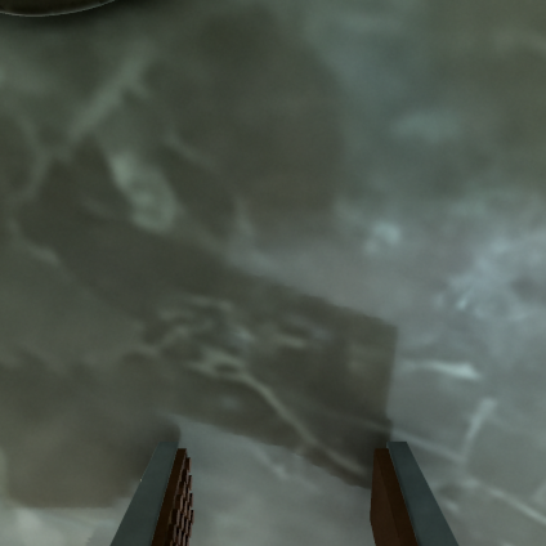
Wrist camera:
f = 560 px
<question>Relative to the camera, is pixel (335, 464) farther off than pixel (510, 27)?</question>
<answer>Yes</answer>
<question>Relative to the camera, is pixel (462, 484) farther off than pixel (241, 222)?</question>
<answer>Yes</answer>
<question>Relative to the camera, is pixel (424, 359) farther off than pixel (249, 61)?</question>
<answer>Yes</answer>
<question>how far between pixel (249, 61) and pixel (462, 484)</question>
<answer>~11.1 centimetres</answer>
